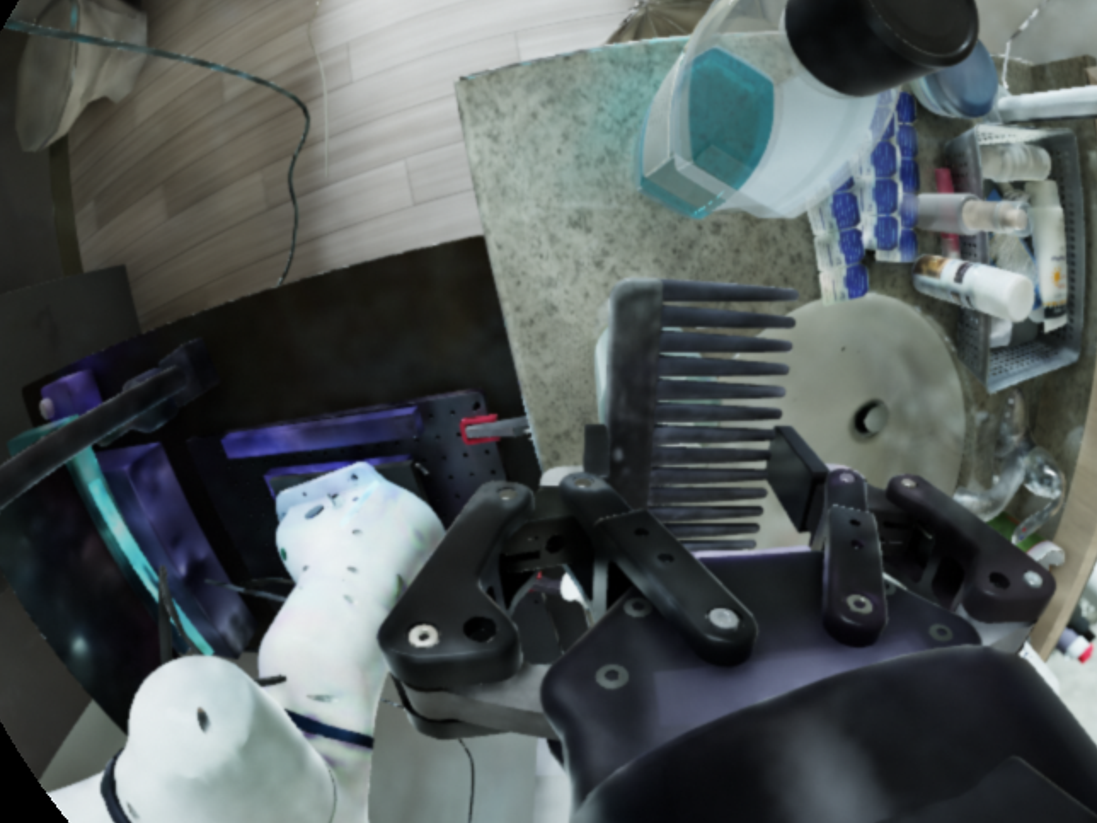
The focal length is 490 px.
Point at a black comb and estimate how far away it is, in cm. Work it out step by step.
Location: (629, 442)
Endpoints: (604, 402), (781, 416)
Span in the image = √((781 - 604)² + (416 - 402)²) = 178 px
Actual span ≈ 6.1 cm
Depth = focal length × actual span / span in the image = 490 × 6.1 / 178 = 16.8 cm
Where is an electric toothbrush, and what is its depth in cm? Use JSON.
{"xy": [1075, 108], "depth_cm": 21.6}
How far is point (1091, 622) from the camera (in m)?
0.32
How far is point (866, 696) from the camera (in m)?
0.04
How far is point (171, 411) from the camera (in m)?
0.46
